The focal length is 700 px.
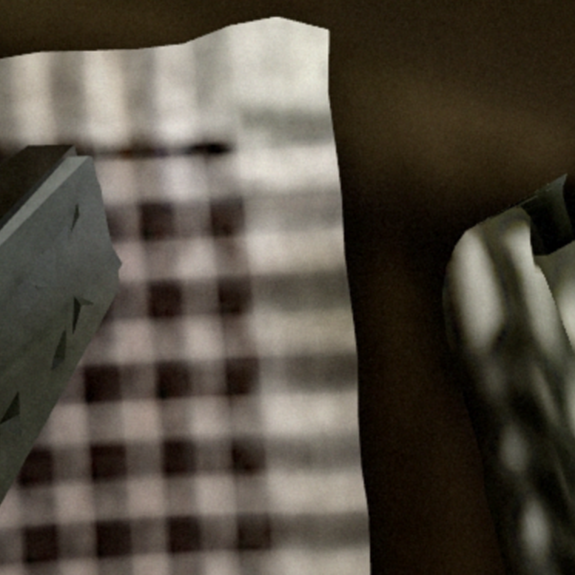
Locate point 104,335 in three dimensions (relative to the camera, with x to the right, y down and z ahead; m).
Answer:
(-0.022, 0.005, 0.092)

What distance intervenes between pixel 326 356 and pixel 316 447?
0.037ft

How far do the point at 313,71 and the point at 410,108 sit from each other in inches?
0.54

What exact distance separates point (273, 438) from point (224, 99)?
0.138 ft

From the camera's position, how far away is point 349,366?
0.086 meters

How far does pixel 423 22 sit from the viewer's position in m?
0.086

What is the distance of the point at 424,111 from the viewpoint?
87mm

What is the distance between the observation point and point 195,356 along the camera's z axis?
0.297 feet

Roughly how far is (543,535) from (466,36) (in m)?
0.061

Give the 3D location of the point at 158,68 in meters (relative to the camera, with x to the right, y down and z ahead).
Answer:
(-0.015, -0.027, 0.086)

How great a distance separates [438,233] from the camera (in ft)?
0.293

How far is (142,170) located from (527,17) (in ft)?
0.173

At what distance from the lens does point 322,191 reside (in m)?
0.084

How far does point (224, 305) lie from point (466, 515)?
42mm

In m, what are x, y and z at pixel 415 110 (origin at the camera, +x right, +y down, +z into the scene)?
(0.017, -0.023, 0.088)

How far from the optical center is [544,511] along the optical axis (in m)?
0.078

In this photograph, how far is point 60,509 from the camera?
0.312 feet

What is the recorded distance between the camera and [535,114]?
8.6cm
